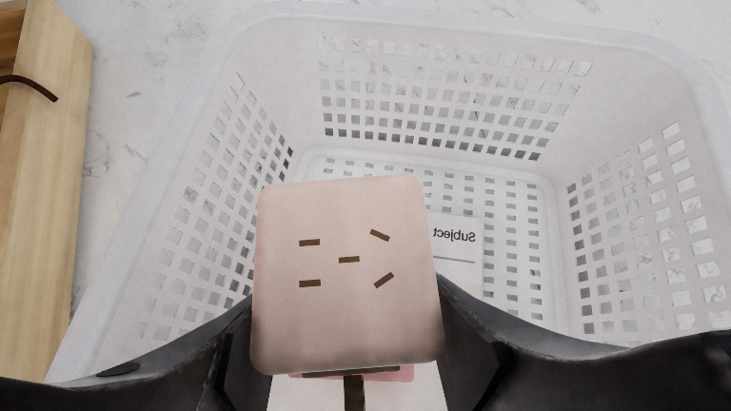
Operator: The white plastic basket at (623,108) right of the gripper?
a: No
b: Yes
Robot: b
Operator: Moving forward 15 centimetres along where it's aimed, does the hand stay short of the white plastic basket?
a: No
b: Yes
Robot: a
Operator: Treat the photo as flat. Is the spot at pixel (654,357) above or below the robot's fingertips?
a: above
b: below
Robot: b
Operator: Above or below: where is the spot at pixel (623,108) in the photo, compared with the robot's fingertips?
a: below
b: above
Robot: b
